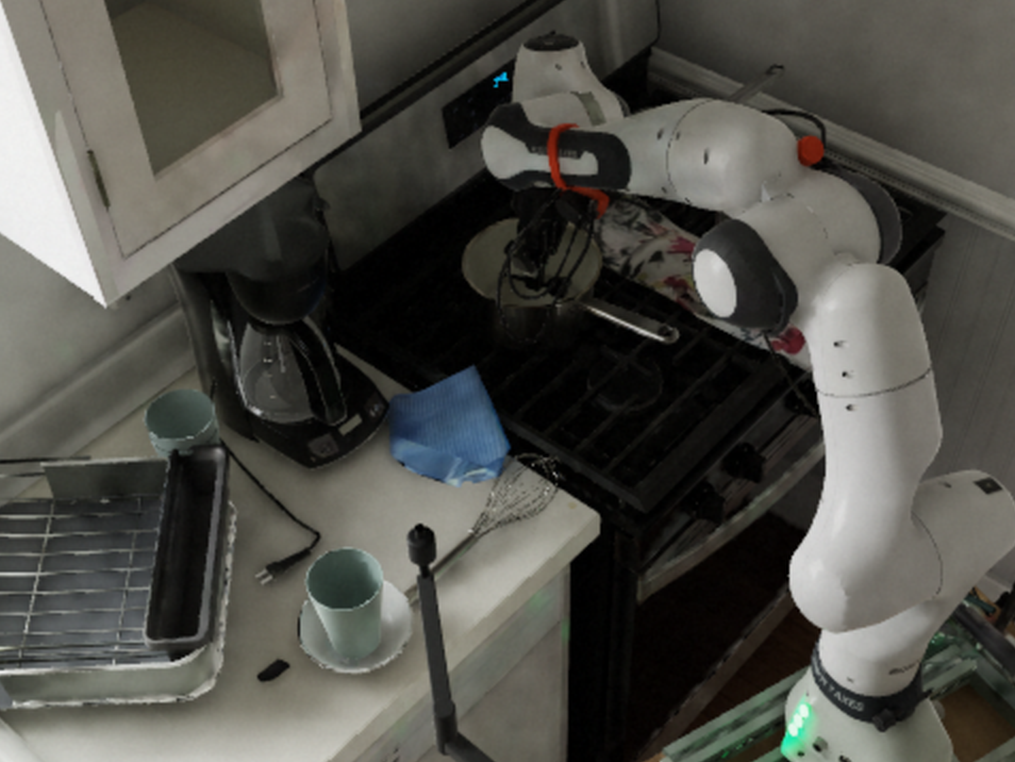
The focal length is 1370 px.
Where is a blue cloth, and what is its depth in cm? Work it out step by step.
Position in the image: (428, 439)
Edges: (393, 456), (497, 415)
Size in the image = √((497 - 393)² + (456 - 415)²) = 112 px
True size ≈ 15.0 cm
Distance = focal length × true size / size in the image = 1370 × 15.0 / 112 = 183.5 cm
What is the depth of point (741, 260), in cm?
130.3
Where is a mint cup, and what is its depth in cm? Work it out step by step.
Position in the image: (335, 577)
Edges: (344, 549), (344, 657)
Size in the image = 657 - 549 = 108 px
True size ≈ 13.3 cm
Distance = focal length × true size / size in the image = 1370 × 13.3 / 108 = 168.7 cm
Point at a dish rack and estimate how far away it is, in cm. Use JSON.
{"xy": [90, 580], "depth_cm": 170.4}
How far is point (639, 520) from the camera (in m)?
1.773
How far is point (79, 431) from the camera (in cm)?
189.8
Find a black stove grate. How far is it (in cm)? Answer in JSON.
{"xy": [675, 462], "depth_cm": 178.4}
